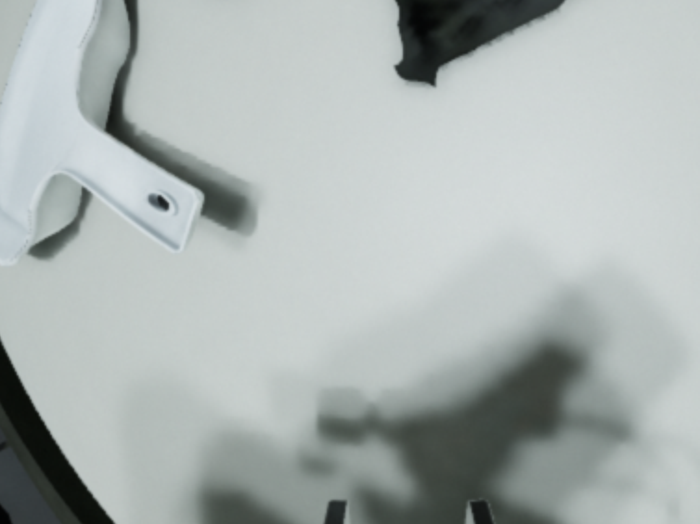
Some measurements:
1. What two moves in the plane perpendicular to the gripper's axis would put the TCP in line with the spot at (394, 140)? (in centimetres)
You'd move 0.5 centimetres to the left and 13.1 centimetres up.
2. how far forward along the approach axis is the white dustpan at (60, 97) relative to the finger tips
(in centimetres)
Roughly 15.1 centimetres ahead of the tips.
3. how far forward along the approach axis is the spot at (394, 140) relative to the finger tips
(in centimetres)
Roughly 9.9 centimetres ahead of the tips.
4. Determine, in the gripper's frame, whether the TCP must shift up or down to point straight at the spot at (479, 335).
To aim directly at the spot at (479, 335), the end effector must shift, in its own frame, up.
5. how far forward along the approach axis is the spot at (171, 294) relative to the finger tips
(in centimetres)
Roughly 12.3 centimetres ahead of the tips.
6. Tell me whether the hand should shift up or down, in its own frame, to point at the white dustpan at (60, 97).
Move up.
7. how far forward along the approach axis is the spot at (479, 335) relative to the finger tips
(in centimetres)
Roughly 8.6 centimetres ahead of the tips.
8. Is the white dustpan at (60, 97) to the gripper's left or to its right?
Looks like left.
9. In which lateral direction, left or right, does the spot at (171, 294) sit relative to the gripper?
Should be left.
